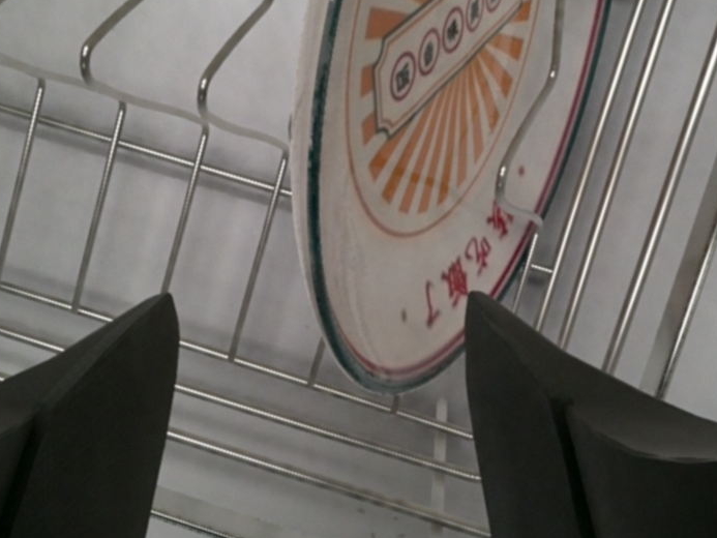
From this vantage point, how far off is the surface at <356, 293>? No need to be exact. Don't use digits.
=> seven inches
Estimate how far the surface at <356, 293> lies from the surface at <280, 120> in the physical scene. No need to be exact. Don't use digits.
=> five inches
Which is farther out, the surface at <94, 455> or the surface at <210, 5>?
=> the surface at <210, 5>
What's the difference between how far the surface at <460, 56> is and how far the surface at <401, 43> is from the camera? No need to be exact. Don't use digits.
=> one inch
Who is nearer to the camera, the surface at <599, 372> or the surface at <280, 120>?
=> the surface at <599, 372>
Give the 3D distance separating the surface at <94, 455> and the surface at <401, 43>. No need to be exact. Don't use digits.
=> four inches
